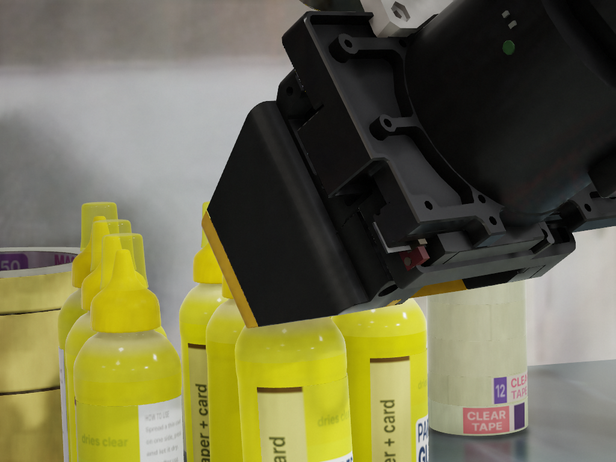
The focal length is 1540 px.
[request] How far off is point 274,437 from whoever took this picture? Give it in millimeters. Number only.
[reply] 439
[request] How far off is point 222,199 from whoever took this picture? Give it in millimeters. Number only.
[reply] 412
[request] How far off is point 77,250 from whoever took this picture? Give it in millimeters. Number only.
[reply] 739
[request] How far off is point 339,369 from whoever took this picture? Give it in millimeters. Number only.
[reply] 444
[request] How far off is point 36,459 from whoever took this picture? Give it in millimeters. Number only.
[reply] 656
